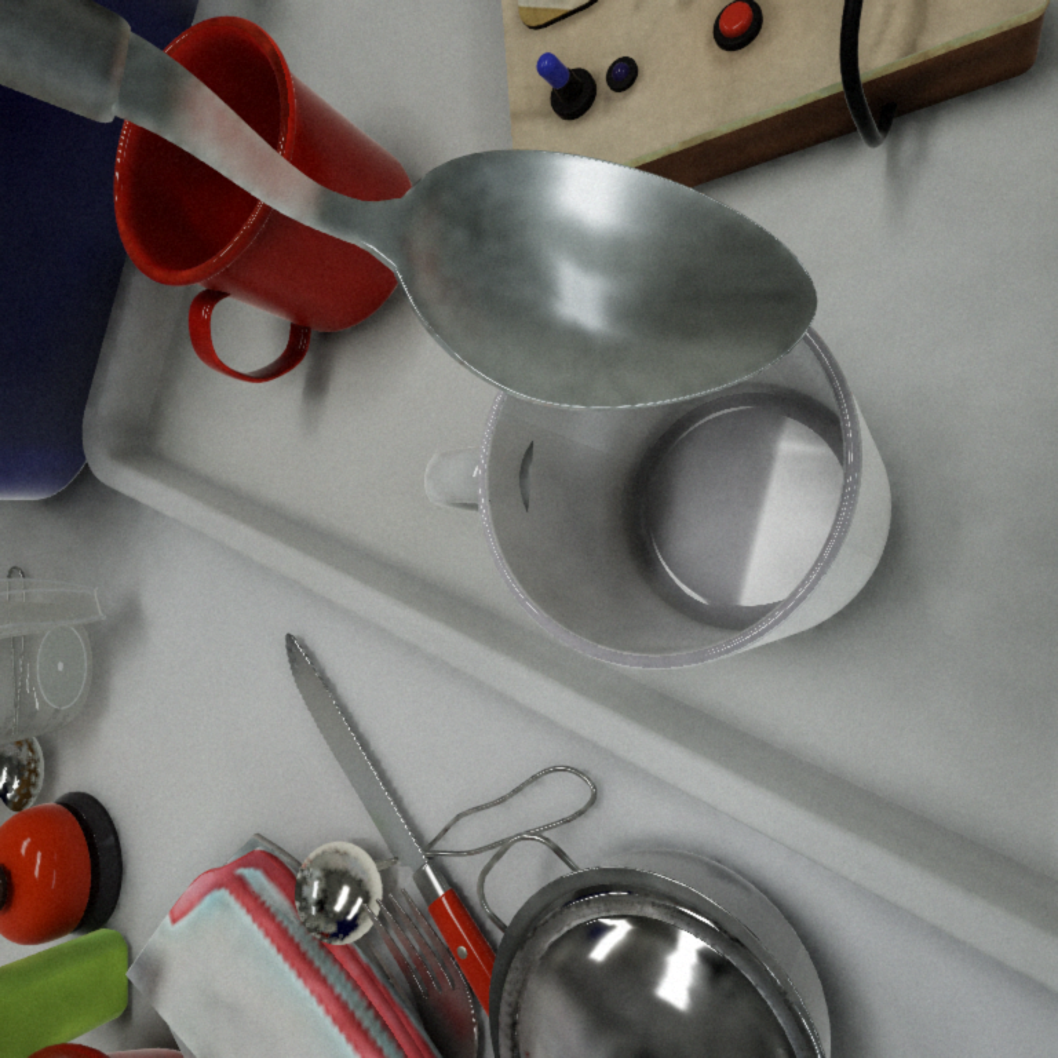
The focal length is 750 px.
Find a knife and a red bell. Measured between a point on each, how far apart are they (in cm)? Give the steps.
Knife: at (339, 733), depth ≈ 30.9 cm
Red bell: at (47, 871), depth ≈ 35.4 cm
Difference across the image ≈ 16.8 cm
Depth difference = 35.4 - 30.9 = 4.5 cm
Distance = √(difference across the image² + depth difference²) = √(16.8² + 4.5²) = 17.4 cm
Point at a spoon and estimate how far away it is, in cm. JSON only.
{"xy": [529, 296], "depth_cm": 11.3}
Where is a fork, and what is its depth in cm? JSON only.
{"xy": [456, 1003], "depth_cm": 27.6}
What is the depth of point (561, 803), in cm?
26.5
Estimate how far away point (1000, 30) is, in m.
0.187
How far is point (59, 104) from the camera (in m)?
0.074
